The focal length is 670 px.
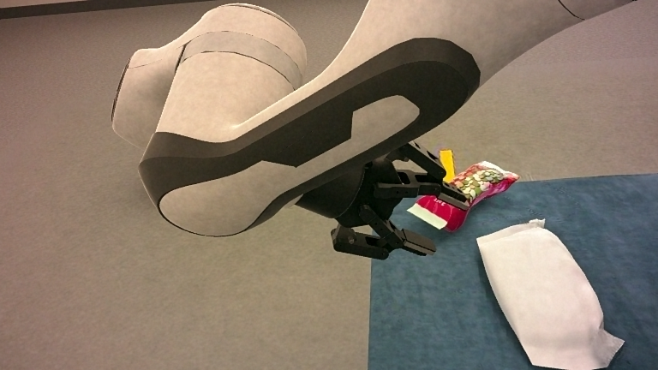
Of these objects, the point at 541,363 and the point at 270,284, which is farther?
the point at 270,284

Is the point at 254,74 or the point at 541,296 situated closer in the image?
the point at 254,74

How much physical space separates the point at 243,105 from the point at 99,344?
5.360 ft

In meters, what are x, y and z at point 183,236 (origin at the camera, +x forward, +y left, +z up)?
(2.306, 0.500, -0.178)

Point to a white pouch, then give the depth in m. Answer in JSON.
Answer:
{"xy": [531, 270], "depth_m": 0.778}

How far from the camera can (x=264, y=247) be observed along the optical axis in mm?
2201

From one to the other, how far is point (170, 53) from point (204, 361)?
55.77 inches

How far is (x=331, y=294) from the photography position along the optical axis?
6.465 feet

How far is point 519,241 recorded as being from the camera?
82.7cm

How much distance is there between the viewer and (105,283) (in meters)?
2.130

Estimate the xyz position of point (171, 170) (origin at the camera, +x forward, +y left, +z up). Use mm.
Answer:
(437, 103, 10)

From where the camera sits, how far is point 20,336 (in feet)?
6.439

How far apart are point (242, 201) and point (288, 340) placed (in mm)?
1447

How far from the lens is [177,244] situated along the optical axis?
2271mm

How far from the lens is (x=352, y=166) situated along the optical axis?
16.42 inches

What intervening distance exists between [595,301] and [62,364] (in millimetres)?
1554

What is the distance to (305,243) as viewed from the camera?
7.205ft
